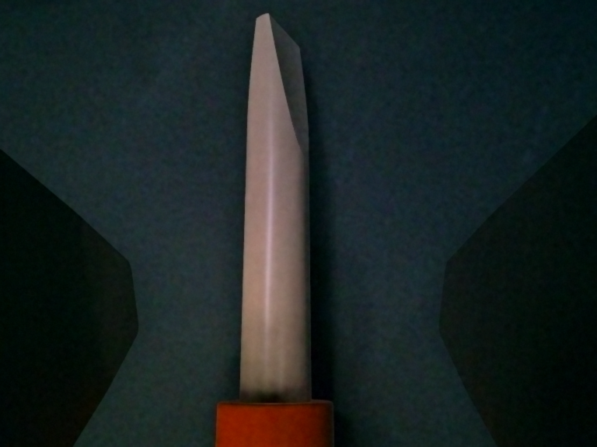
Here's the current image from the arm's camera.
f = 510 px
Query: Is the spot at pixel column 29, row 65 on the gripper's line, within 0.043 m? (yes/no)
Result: No.
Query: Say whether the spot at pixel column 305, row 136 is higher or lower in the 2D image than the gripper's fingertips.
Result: The spot at pixel column 305, row 136 is higher in the 2D image.
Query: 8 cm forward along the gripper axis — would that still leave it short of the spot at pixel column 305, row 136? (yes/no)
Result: No.
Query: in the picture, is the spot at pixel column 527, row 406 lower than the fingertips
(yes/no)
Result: Yes.
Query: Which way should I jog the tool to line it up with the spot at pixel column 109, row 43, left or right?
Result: Measured against the claw, the spot at pixel column 109, row 43 lies left.
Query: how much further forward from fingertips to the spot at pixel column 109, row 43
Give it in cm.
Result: Only counting the approach direction, the spot at pixel column 109, row 43 is forward of the fingertip plane by 6.3 cm.
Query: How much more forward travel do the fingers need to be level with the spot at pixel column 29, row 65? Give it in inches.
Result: The remaining forward travel before the fingers are even with the spot at pixel column 29, row 65 is 2.4 in.
